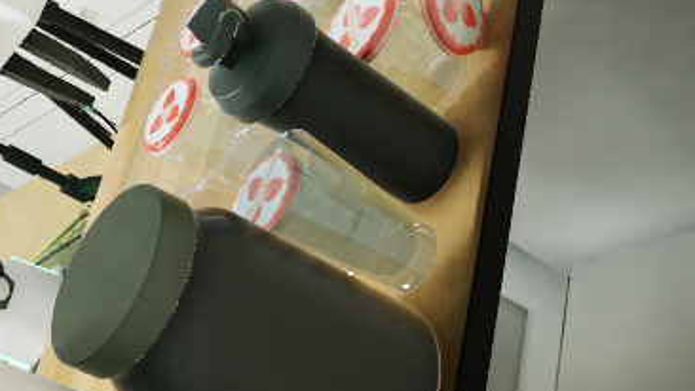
What distance separates pixel x=599, y=120 from the camera? Answer: 56.9 in
Is the dark tub located at x=262, y=327 less than 14 in out from the lens? Answer: no
Taking pixel x=331, y=357 as the reference, how far behind it is pixel x=682, y=342 in depth? Answer: 34.0 in
What is the distance between the camera and pixel x=21, y=348? Answer: 65.0 in
Which is at a greater distance from the camera, pixel x=327, y=329 or pixel x=63, y=158? Answer: pixel x=63, y=158
How far from the camera would you say pixel x=185, y=304 is? Answer: 26.6 in
Estimate, in the real 3D scene, the distance from pixel x=21, y=348 to the dark tub located at x=262, y=327. Answer: 41.5 in
